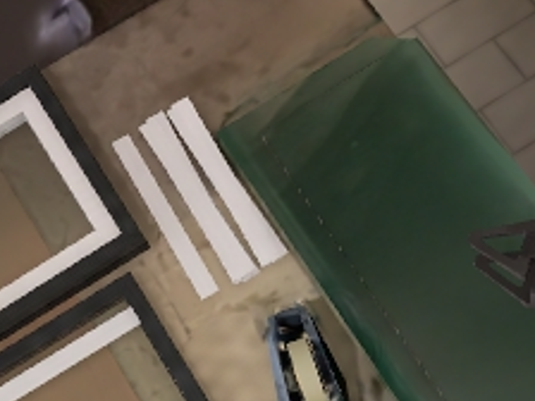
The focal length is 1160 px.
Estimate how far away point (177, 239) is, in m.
1.602
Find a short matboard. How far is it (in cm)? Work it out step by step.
Location: (235, 199)
Edge pixels: (174, 104), (275, 260)
Apparent span = √((275 - 174)² + (260 - 104)²) = 186 px
Actual span ≈ 27.4 cm
Depth = focal length · actual span / apparent span = 1160 · 27.4 / 186 = 170.9 cm
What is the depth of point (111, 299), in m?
1.568
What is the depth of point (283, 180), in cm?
156.3
